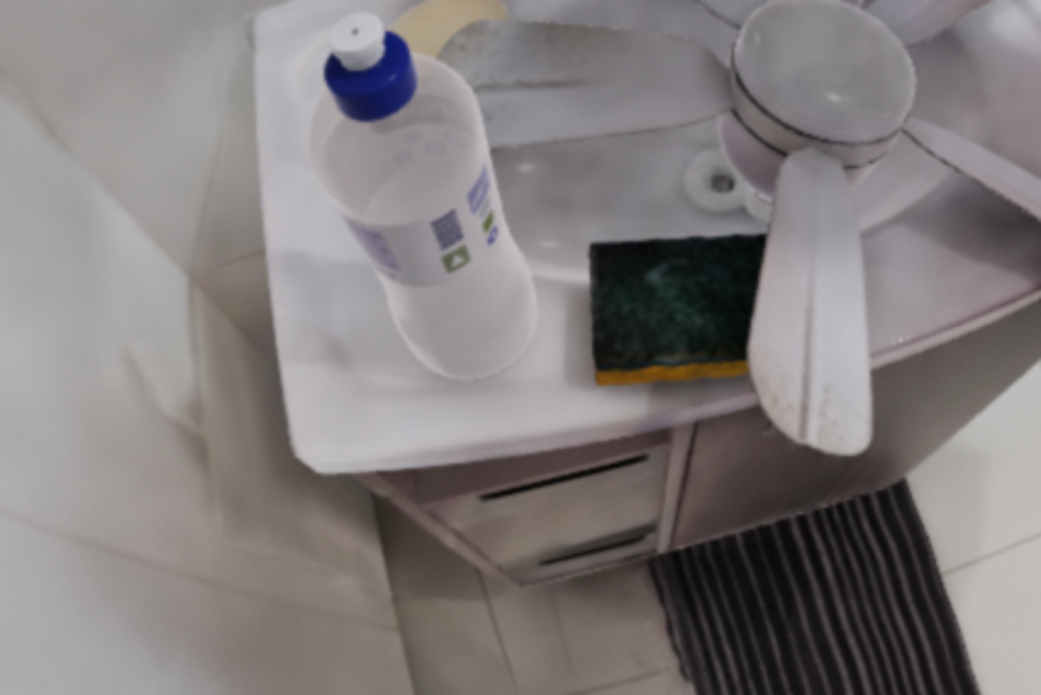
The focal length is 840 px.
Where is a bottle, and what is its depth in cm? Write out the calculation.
Position in the image: (481, 303)
Edges: (363, 251), (497, 192)
Size in pixels = sqrt((497 - 363)^2 + (251 - 192)^2) = 146 px
Physical size ≈ 5.2 cm
Distance = focal length * physical size / size in pixels = 840 * 5.2 / 146 = 29.9 cm
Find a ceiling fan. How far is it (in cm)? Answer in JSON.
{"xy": [808, 74], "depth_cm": 36.4}
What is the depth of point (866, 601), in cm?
111.2
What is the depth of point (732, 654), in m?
1.084
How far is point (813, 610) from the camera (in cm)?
110.8
